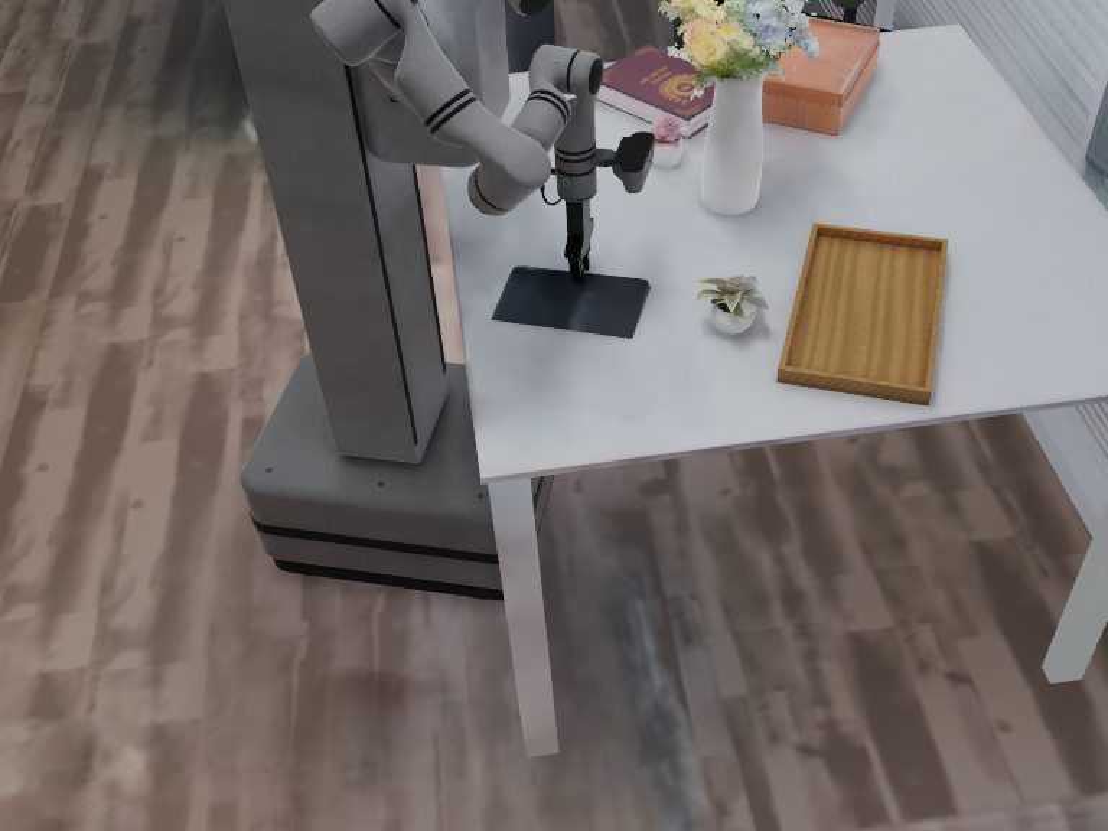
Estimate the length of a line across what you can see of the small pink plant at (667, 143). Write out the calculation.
Physical span ≈ 8.3 cm
Edges: (667, 115), (667, 166)
Span in the image = 166 - 115 = 51 px
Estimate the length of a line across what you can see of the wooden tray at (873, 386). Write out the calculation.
Physical span ≈ 19.1 cm
Edges: (783, 372), (930, 395)
Span in the image = √((930 - 783)² + (395 - 372)²) = 149 px
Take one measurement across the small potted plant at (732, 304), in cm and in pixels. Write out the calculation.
Physical span ≈ 8.6 cm
Edges: (728, 275), (736, 333)
Span in the image = √((736 - 728)² + (333 - 275)²) = 59 px
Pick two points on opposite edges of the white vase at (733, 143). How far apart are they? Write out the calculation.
Physical span ≈ 8.8 cm
Edges: (705, 141), (763, 146)
Span in the image = √((763 - 705)² + (146 - 141)²) = 58 px
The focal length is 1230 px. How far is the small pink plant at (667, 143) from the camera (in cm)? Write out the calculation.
Distance from the camera = focal length · physical span / span in the image = 1230 · 8.3 / 51 = 200.2 cm
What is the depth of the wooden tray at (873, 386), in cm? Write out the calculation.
Distance from the camera = focal length · physical span / span in the image = 1230 · 19.1 / 149 = 157.7 cm
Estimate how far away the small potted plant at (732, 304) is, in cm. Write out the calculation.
Distance from the camera = focal length · physical span / span in the image = 1230 · 8.6 / 59 = 179.3 cm
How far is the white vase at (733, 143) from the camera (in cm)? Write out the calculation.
Distance from the camera = focal length · physical span / span in the image = 1230 · 8.8 / 58 = 186.6 cm
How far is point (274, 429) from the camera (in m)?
2.333
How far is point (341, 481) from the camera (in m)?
2.228
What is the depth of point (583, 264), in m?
1.806
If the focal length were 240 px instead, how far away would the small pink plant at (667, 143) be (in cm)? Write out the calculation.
Distance from the camera = focal length · physical span / span in the image = 240 · 8.3 / 51 = 39.1 cm
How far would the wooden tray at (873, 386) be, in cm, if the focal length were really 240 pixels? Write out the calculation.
Distance from the camera = focal length · physical span / span in the image = 240 · 19.1 / 149 = 30.8 cm
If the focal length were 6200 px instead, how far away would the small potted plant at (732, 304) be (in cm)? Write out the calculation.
Distance from the camera = focal length · physical span / span in the image = 6200 · 8.6 / 59 = 903.7 cm
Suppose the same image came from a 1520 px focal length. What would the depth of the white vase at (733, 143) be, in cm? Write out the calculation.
Distance from the camera = focal length · physical span / span in the image = 1520 · 8.8 / 58 = 230.6 cm
